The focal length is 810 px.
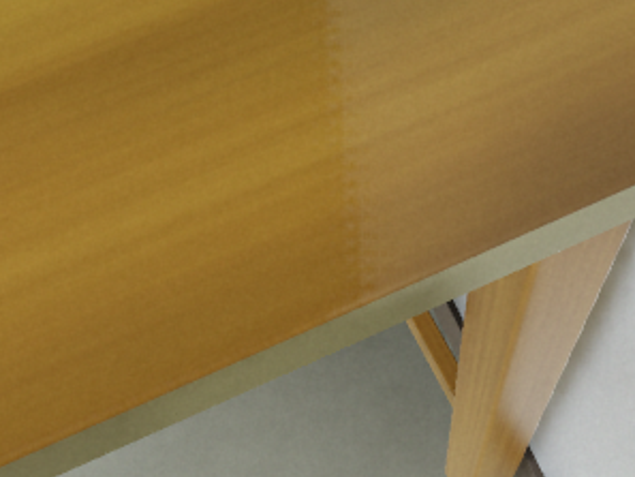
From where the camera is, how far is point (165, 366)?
0.25m

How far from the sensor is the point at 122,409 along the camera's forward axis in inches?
9.72

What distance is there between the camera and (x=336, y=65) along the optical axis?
30.3 cm

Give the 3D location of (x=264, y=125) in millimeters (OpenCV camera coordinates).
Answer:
(-19, -39, 293)

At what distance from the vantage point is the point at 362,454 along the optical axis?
0.98 meters

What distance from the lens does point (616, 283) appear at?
1.666ft

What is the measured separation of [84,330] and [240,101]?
10.0 cm

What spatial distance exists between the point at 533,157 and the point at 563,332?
9.72 inches

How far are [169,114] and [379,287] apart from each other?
0.10 meters

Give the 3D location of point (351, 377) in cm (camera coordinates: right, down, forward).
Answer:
(4.4, 17.9, 102.9)

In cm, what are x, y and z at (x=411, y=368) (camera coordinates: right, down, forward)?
(12.0, 16.7, 102.5)

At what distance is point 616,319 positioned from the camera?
20.76 inches

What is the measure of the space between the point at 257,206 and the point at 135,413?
7.9cm

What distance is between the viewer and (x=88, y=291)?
268 mm

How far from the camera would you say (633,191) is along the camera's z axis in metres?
0.27

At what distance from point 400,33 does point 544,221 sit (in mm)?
92

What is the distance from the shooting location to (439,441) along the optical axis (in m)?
0.97

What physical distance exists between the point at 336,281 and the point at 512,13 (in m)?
0.12
